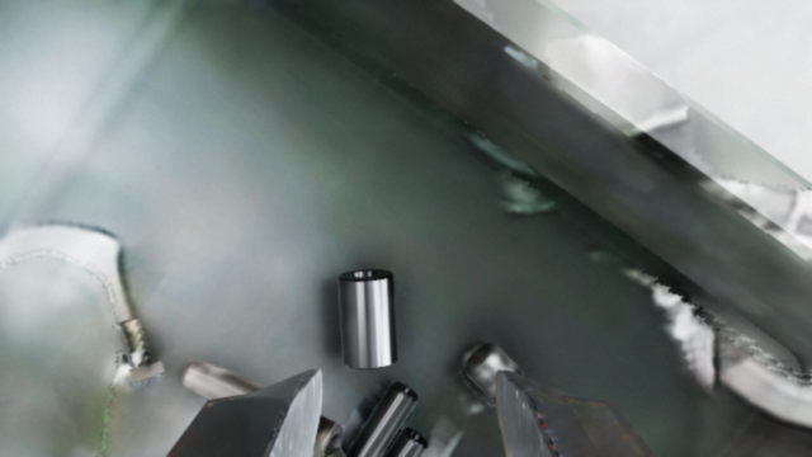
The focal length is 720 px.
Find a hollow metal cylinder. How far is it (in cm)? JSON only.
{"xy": [377, 297], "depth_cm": 19.3}
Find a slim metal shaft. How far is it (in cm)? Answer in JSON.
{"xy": [401, 397], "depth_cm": 20.3}
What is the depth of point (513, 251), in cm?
20.7
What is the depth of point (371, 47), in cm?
18.9
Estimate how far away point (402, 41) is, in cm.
17.0
